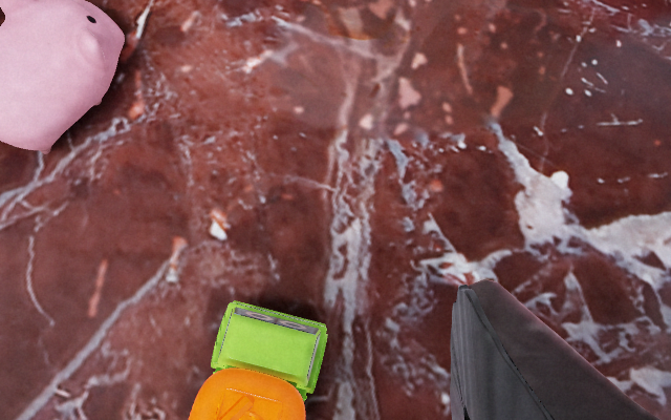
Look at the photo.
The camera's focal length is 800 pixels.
distance camera pixel column 348, row 379 -> 20.8 cm
Find the depth of pixel column 52, row 126. -> 20.4 cm
what's the real distance pixel column 50, row 359 to pixel column 348, row 379 -> 7.6 cm
Compare pixel column 50, row 359 with pixel column 647, row 164: which one is closer to the camera? -> Pixel column 50, row 359
how far is pixel column 52, row 126 from pixel column 643, row 180 in real life -> 16.6 cm
Can you tell how far pixel column 104, row 361 is from the camera? -> 20.3 cm
Let me know the depth of pixel column 144, row 174. -> 21.9 cm
